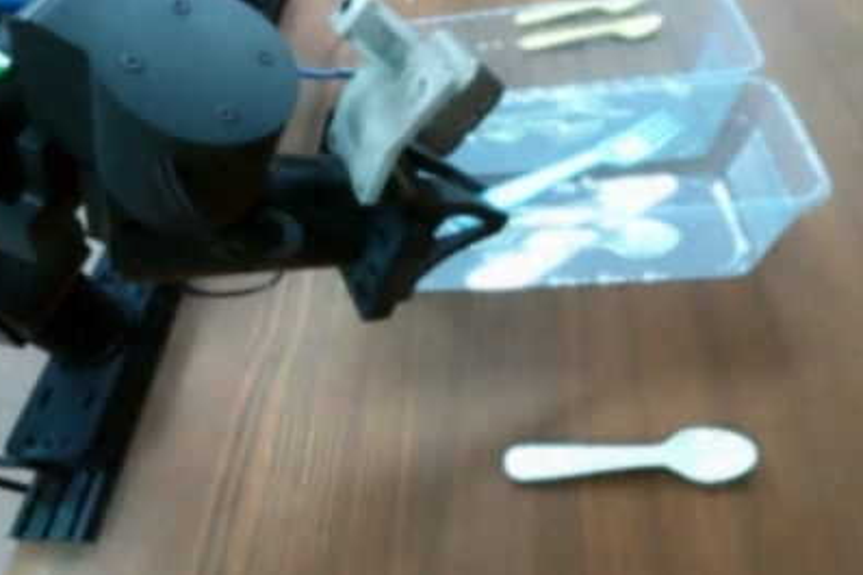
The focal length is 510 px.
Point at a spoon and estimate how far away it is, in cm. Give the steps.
Position in the image: (718, 445)
Edge pixels: (507, 455), (754, 455)
Size in the image = 754 - 507 = 247 px
True size ≈ 15.8 cm
Distance = focal length · true size / size in the image = 510 · 15.8 / 247 = 32.6 cm
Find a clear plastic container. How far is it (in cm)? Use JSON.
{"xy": [701, 27], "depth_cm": 49.4}
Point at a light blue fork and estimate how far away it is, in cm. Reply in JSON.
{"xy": [514, 189], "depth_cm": 31.3}
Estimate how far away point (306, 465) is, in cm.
38.6
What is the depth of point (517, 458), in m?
0.357
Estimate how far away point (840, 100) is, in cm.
50.1
